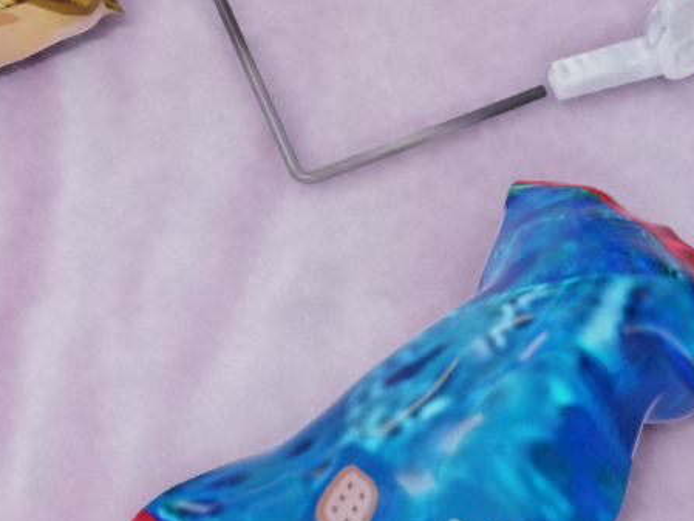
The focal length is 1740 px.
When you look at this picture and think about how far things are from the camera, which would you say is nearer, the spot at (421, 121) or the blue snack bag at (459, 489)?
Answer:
The blue snack bag at (459, 489) sits closer.
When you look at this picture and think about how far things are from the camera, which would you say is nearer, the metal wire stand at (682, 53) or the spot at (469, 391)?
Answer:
The spot at (469, 391) sits closer.
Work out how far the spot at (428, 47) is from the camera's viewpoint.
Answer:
60.4 cm.
